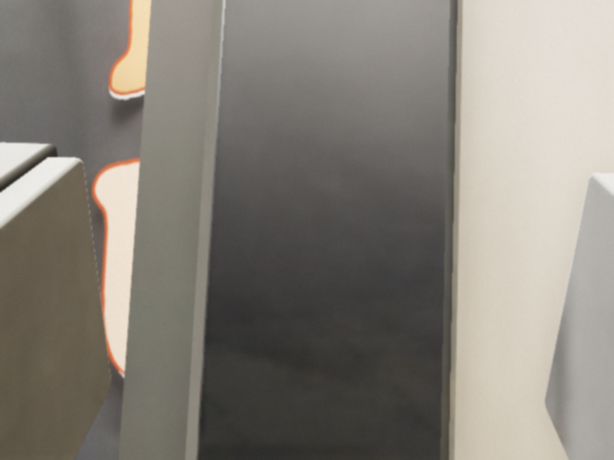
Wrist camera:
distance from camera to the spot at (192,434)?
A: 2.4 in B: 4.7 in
B
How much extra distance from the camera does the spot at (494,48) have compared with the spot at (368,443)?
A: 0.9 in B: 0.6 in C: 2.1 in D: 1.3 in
D
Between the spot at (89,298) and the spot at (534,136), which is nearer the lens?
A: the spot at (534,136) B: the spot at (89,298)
B
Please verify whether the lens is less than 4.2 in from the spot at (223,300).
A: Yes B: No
A
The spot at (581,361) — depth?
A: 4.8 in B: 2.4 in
B
